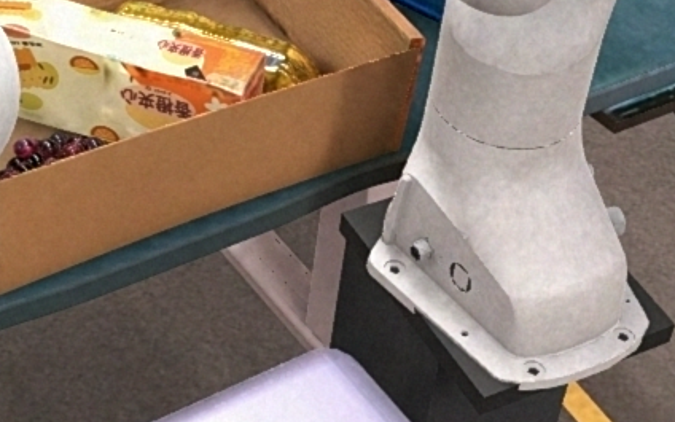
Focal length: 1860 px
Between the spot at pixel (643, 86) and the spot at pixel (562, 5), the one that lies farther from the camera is the spot at pixel (643, 86).
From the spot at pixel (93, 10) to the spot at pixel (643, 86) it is 0.5 m.
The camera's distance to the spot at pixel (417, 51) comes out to 1.4 m.
